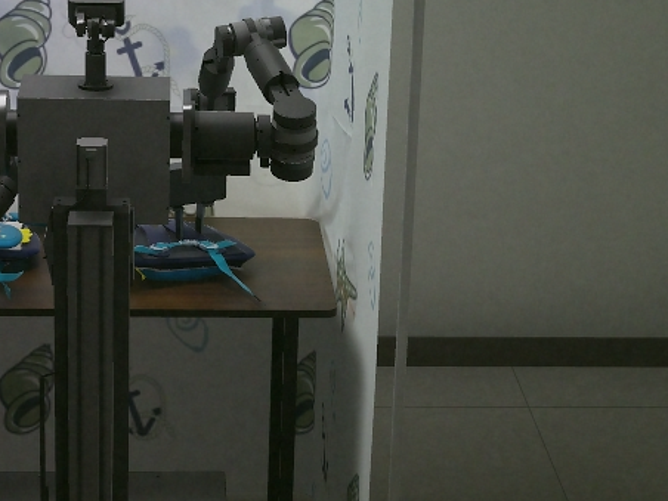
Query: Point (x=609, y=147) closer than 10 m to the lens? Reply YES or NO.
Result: YES
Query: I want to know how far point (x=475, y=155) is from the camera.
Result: 5.52 m
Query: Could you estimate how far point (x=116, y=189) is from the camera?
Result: 3.72 m
